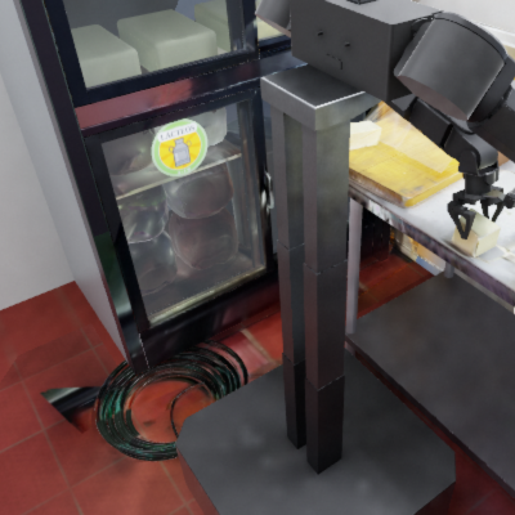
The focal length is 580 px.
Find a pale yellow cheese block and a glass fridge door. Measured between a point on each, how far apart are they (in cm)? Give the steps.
Pale yellow cheese block: pixel (489, 233), depth ~ 129.2 cm
Glass fridge door: pixel (201, 204), depth ~ 186.0 cm
Offset across the image ~ 76.2 cm
Depth offset = 186.0 - 129.2 = 56.8 cm
Total distance = sqrt(offset across the image**2 + depth offset**2) = sqrt(76.2**2 + 56.8**2) = 95.0 cm
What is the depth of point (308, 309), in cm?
120.0
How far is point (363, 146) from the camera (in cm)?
165.2
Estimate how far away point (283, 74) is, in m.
0.99
